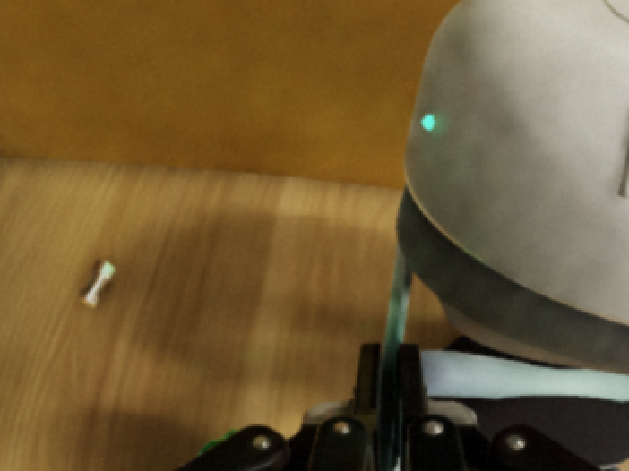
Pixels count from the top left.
depth of the spot at (174,249): 30.7 cm
depth of the spot at (592,163): 6.3 cm
depth of the spot at (405,299): 15.5 cm
